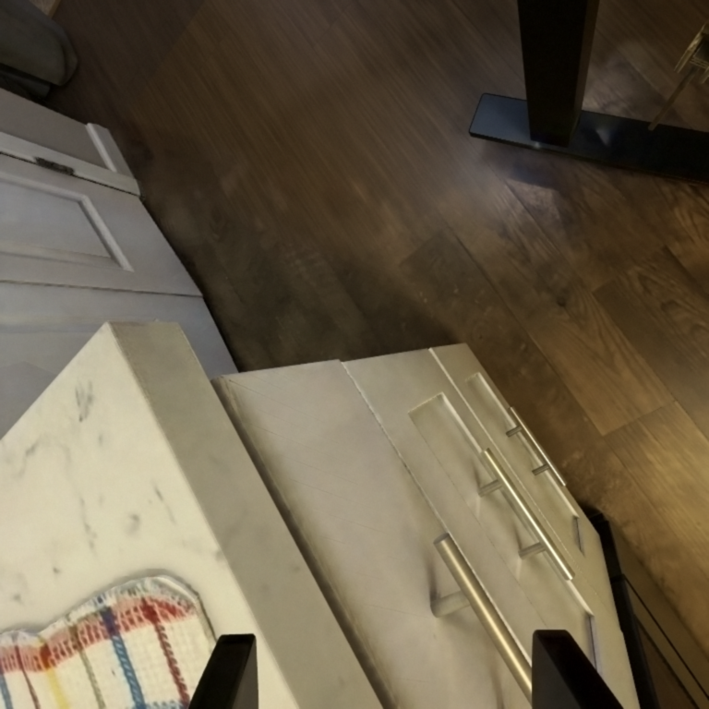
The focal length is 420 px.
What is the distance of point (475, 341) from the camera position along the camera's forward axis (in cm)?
100.4

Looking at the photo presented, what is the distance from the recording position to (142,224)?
1.33 metres

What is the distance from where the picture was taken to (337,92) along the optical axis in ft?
3.69

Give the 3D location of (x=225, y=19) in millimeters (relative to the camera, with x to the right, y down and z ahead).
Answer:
(-388, -1008, 1268)

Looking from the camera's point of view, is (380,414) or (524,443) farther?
(524,443)

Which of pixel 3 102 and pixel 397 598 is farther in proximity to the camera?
pixel 3 102

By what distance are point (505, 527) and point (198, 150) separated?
1384 millimetres

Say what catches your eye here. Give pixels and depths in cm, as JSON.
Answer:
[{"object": "white drawer", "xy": [558, 516], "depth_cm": 69.3}, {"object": "white closet door", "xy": [86, 214], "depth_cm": 117.2}]

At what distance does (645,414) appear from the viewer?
34.10 inches

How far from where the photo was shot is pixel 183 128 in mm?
1364

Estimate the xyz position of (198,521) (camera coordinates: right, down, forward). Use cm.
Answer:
(-6.1, 6.4, 16.3)

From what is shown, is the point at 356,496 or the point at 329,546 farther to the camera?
the point at 356,496

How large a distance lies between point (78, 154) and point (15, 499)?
1466 mm

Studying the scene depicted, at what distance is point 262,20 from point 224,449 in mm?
1447

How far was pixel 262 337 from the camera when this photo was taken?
4.176 ft

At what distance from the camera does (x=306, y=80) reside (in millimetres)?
1162

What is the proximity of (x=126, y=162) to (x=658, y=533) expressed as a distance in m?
1.87

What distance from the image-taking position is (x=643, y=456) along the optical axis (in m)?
0.87
